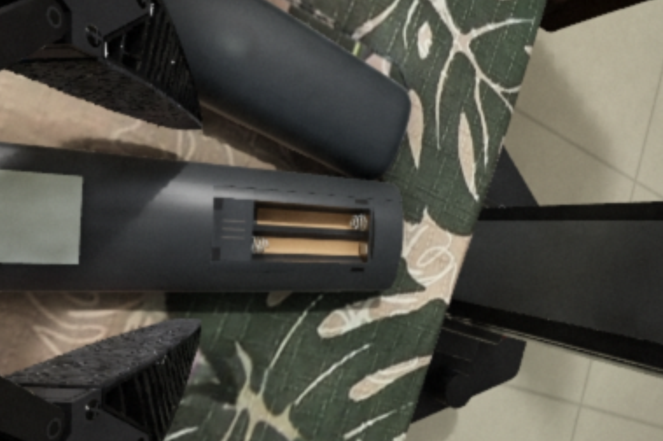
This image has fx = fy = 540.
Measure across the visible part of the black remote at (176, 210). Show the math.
Actual span ≈ 4.7 cm
Opposite edges: (176, 159), (176, 292)
Apparent span = 292 - 159 = 133 px
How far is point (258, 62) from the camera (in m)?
0.196
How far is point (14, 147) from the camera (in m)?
0.169
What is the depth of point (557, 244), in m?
0.557
